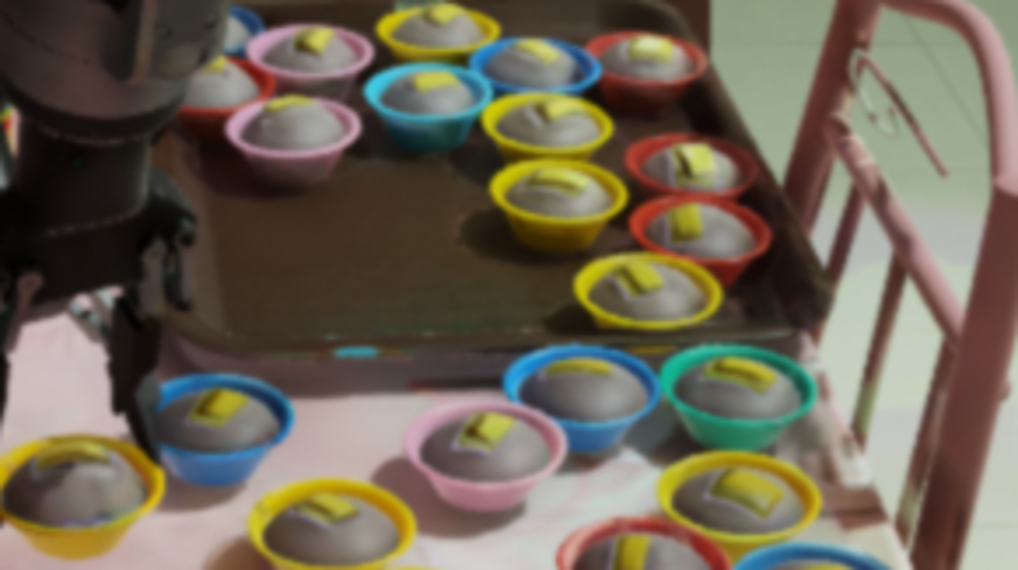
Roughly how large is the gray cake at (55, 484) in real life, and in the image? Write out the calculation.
Physical span: about 6.1 cm
Opposite edges: (3, 484), (146, 484)
Span in the image = 146 - 3 = 143 px
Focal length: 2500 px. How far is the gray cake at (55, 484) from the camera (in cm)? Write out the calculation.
Distance from the camera = focal length * physical span / span in the image = 2500 * 6.1 / 143 = 106.6 cm
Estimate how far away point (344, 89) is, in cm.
153.3
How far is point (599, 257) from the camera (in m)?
1.39
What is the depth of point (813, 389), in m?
1.23
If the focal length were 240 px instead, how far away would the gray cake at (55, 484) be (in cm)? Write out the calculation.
Distance from the camera = focal length * physical span / span in the image = 240 * 6.1 / 143 = 10.2 cm
